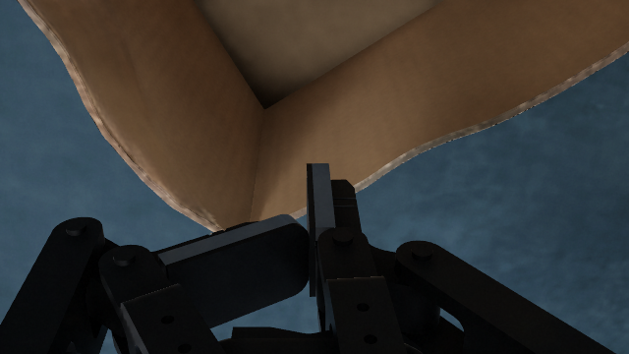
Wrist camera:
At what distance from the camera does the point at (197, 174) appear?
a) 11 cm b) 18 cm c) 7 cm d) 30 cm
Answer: d
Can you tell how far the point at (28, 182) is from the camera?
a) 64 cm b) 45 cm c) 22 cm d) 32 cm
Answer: b
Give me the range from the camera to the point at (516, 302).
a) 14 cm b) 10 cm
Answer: a
